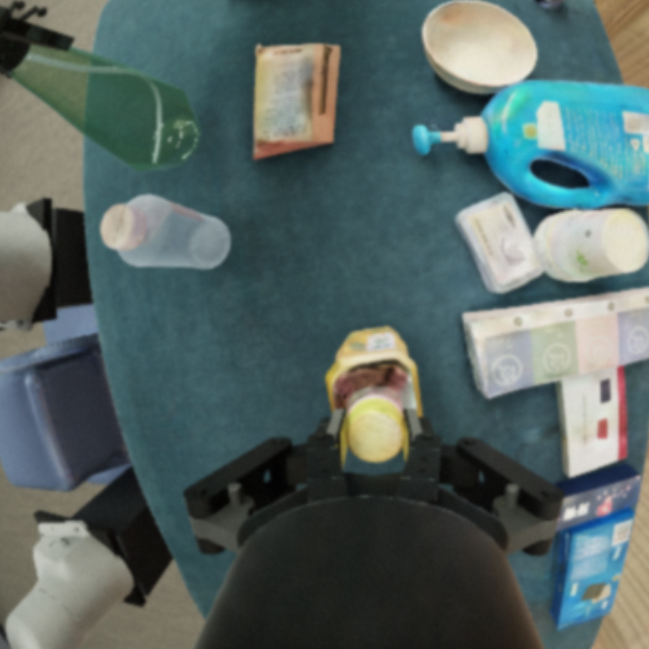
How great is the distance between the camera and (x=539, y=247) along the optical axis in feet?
1.106

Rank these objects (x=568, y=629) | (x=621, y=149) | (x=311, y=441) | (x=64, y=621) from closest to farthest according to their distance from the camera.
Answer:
(x=311, y=441) < (x=621, y=149) < (x=64, y=621) < (x=568, y=629)

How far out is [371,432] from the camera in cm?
18.9

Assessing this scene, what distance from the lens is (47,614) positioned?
31.8 cm

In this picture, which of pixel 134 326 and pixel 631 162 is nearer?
pixel 631 162

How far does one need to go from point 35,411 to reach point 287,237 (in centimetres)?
45.0

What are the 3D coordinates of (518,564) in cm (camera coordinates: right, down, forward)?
(25.8, 32.8, 39.8)

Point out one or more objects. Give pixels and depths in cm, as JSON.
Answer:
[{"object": "beige bowl", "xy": [482, 65], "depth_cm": 33.3}, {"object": "clear water bottle", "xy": [206, 246], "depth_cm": 33.6}, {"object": "yellow tea bottle", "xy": [371, 374], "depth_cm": 22.8}, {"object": "blue detergent bottle", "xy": [628, 152], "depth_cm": 26.1}, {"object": "blue cookie box", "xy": [591, 546], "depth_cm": 33.2}]

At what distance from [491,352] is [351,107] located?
0.961 ft

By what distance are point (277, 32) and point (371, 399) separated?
0.434 metres

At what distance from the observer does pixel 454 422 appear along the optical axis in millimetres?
389

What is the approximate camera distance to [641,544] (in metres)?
0.626

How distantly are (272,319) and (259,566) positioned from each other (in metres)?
0.351

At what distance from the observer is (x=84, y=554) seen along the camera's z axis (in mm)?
442

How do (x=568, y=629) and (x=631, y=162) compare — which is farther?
(x=568, y=629)

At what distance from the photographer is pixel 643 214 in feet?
1.065

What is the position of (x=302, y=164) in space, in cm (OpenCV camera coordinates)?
(-2.7, -16.9, 38.0)

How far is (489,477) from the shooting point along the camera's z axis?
12.5cm
